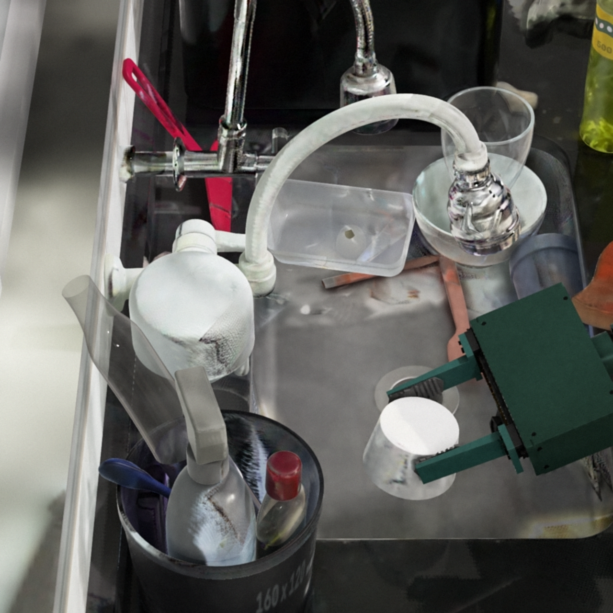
Between the clear plastic container at (319, 241) and the white faucet at (473, 210), the greater distance from the camera belongs to the clear plastic container.
Between point (541, 12) and point (326, 499), the greater distance from the camera belongs to point (541, 12).
Between point (349, 435) and point (398, 432), the greater distance from the camera belongs to point (349, 435).
Between point (248, 82) and point (154, 471), the greater distance from the camera belongs to point (248, 82).
Along the camera's viewing axis, point (503, 411) is 1.65 meters out.
In the real scene, the clear plastic container at (319, 241) and point (349, 435) are separated by 0.27 meters, point to point.
The actual distance between point (398, 432) and the white faucet at (473, 210) is close to 0.21 meters.
